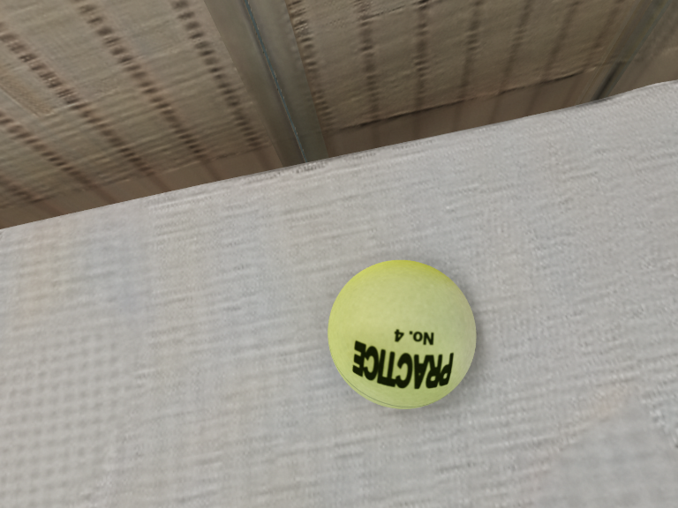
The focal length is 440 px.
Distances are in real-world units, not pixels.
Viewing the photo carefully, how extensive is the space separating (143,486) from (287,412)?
82 millimetres

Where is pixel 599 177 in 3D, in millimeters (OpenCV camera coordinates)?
(147, -43, 249)

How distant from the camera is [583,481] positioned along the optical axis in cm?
20.2

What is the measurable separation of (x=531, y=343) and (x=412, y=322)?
0.299 feet

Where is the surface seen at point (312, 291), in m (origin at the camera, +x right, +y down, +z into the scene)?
(-0.015, 0.021, 0.249)

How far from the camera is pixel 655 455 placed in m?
0.202

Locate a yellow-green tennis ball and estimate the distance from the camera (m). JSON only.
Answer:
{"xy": [394, 317], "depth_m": 0.171}

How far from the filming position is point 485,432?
215 millimetres

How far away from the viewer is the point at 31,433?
241mm

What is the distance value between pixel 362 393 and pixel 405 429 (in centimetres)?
4.9

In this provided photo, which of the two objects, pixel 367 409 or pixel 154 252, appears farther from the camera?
pixel 154 252

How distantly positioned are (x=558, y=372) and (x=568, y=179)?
0.108 meters

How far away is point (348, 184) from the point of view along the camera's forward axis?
268 mm

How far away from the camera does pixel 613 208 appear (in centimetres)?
24.2

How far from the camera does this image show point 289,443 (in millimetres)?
225

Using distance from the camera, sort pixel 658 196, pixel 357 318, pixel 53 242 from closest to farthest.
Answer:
pixel 357 318, pixel 658 196, pixel 53 242

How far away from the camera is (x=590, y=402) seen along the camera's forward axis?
0.213 m

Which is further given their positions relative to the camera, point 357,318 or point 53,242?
point 53,242
